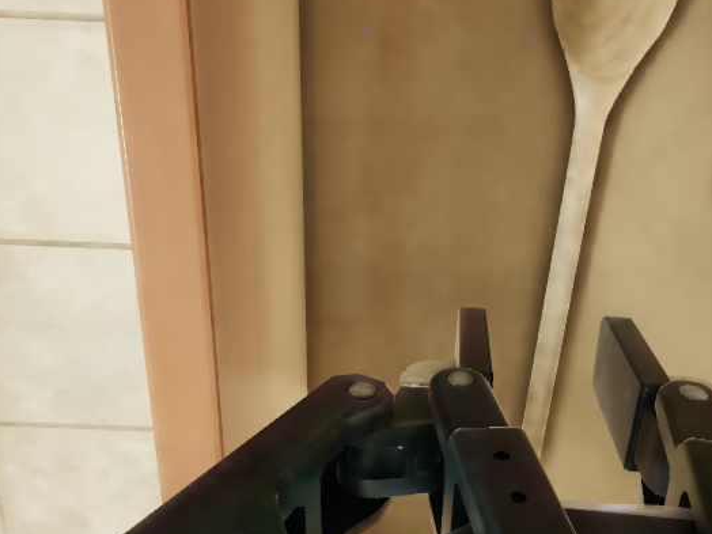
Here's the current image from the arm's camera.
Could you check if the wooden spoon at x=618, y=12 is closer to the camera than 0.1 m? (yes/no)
no

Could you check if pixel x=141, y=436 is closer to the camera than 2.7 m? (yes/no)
yes

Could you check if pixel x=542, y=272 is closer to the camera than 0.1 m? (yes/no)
no

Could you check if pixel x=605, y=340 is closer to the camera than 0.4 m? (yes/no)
yes

